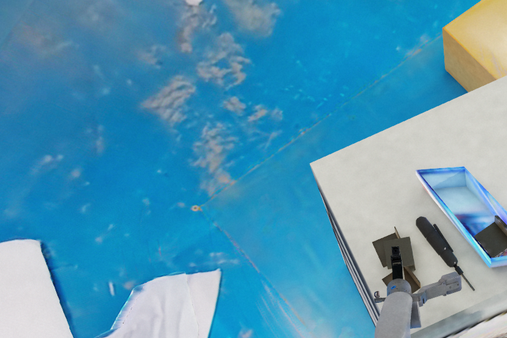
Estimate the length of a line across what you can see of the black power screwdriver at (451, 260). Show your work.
Real size ≈ 24.2 cm
Edge pixels: (420, 216), (473, 291)
Size in the image = √((473 − 420)² + (291 − 216)²) = 92 px
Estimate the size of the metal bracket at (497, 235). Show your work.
Real size ≈ 7.8 cm
Edge pixels: (483, 247), (506, 228)
Size in the image = √((506 − 483)² + (247 − 228)²) = 30 px
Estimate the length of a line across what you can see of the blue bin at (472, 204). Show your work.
Real size ≈ 12.4 cm
Edge pixels: (460, 232), (494, 199)
Size in the image = √((494 − 460)² + (232 − 199)²) = 47 px
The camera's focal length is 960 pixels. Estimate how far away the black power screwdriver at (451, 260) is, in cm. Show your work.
Depth = focal length × real size ÷ size in the image = 960 × 24.2 ÷ 92 = 252.5 cm
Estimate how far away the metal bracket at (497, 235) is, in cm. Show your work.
Depth = focal length × real size ÷ size in the image = 960 × 7.8 ÷ 30 = 249.6 cm
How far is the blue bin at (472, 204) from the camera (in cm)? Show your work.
Depth = focal length × real size ÷ size in the image = 960 × 12.4 ÷ 47 = 253.3 cm
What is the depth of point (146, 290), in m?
3.41
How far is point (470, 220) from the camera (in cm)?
252.6
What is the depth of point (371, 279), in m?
2.50
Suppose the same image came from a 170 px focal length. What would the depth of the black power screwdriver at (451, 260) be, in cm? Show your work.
Depth = focal length × real size ÷ size in the image = 170 × 24.2 ÷ 92 = 44.7 cm
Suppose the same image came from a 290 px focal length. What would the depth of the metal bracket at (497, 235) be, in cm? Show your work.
Depth = focal length × real size ÷ size in the image = 290 × 7.8 ÷ 30 = 75.4 cm
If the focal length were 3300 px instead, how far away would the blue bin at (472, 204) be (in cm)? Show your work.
Depth = focal length × real size ÷ size in the image = 3300 × 12.4 ÷ 47 = 870.6 cm
